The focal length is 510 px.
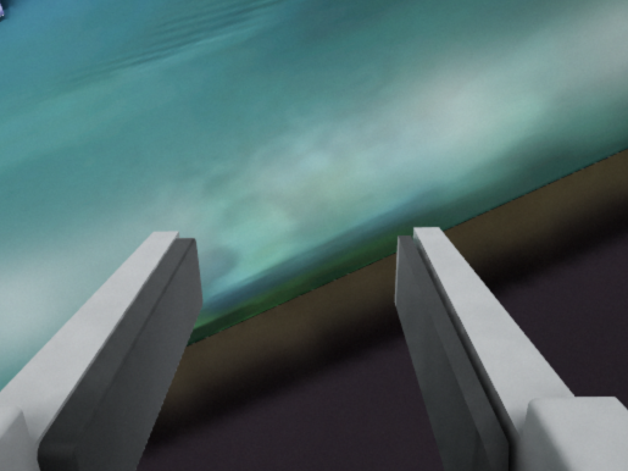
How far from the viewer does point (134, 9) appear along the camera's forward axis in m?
0.232

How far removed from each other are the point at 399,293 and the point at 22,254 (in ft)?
0.662

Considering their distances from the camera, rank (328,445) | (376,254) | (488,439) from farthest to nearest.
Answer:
(328,445) → (376,254) → (488,439)

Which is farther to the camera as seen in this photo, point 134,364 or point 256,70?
point 256,70

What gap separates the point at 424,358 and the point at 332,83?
0.187 metres

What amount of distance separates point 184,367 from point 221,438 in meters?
0.147

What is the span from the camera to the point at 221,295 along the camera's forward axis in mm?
222

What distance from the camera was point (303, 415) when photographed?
0.937 metres

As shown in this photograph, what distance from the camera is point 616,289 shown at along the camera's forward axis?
952 millimetres

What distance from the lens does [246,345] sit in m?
0.947

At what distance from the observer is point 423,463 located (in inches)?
36.60

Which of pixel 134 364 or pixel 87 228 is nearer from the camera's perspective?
pixel 134 364

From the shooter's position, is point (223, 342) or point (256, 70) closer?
point (256, 70)

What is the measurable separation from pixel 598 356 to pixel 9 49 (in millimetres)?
1024

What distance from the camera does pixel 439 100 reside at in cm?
22.8

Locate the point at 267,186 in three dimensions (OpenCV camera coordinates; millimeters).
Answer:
(-21, -22, 225)

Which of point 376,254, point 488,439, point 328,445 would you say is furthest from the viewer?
point 328,445

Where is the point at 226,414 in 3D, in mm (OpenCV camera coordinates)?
(-163, 331, 938)

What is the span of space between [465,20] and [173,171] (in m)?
0.148

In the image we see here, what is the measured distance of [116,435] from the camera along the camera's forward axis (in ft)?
0.158

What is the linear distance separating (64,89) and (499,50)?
0.197 metres

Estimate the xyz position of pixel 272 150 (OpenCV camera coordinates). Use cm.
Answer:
(-1.8, -3.8, 22.7)

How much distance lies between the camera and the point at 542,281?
95.3 centimetres
